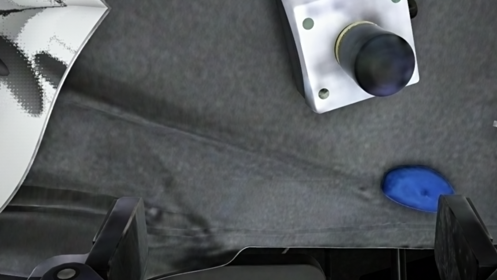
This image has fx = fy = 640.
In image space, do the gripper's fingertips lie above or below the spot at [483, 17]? Below.
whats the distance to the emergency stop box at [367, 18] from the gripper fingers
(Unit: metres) 0.227 m.
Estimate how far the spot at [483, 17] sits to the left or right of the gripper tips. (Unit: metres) 0.149 m right.
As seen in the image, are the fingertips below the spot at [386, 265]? No.
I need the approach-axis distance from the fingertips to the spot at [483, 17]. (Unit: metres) 0.306 m.
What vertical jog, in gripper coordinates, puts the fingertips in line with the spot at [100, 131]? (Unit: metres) 0.070 m down.
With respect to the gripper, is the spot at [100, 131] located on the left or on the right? Left.
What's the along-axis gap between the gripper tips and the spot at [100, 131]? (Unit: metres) 0.238 m.
